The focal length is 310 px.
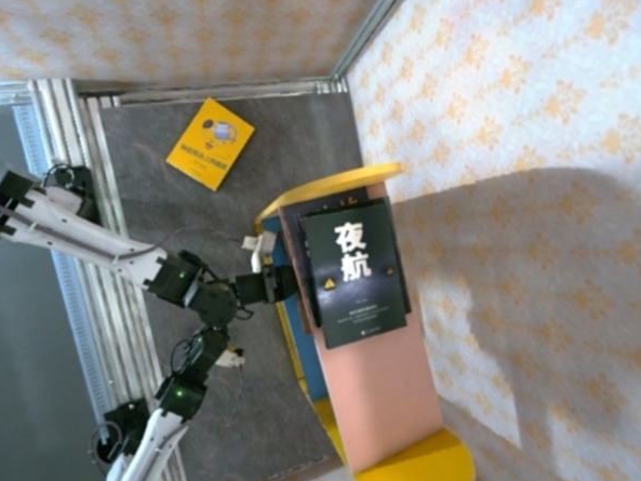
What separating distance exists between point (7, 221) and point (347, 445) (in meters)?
0.601

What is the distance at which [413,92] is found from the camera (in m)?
0.723

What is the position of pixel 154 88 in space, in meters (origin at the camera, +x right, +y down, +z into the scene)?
(-0.465, -0.422, 0.866)

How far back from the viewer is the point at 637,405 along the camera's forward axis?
1.394ft

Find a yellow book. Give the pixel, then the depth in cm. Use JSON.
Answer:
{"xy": [208, 159], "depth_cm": 84.4}

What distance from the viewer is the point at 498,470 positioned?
69.9 cm

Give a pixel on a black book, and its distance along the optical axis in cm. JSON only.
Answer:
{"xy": [352, 295], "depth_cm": 49.6}

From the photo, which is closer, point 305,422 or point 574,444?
point 574,444

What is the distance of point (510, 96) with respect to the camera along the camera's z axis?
0.511 meters

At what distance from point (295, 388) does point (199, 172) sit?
683 mm

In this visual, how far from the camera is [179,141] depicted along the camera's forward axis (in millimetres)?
824

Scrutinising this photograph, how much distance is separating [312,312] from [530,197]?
0.398 metres

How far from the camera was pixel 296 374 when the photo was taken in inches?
36.24

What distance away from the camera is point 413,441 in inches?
22.49

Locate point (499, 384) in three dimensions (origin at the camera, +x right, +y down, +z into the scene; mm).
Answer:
(373, 302, 648)

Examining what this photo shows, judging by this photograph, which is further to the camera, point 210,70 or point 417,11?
point 210,70

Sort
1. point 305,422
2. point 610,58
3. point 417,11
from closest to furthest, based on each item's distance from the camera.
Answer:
point 610,58, point 417,11, point 305,422

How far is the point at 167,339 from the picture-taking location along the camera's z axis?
0.815m
